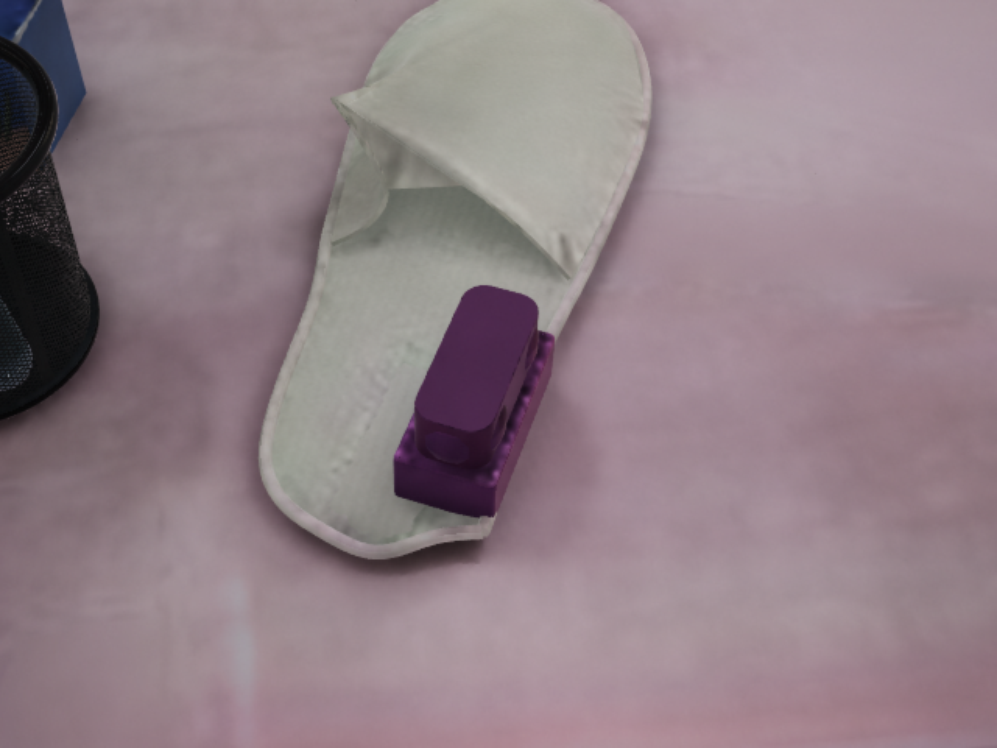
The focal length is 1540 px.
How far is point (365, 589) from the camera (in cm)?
45.4
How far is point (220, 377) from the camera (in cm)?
50.5
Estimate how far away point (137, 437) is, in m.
0.490
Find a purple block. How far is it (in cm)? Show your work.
Pixel: (480, 360)
Edges: (435, 507), (520, 293)
Apparent size = sqrt((520 - 435)^2 + (507 - 293)^2) = 230 px
Actual size: about 7.0 cm
Depth = focal length * actual size / apparent size = 1540 * 7.0 / 230 = 46.9 cm
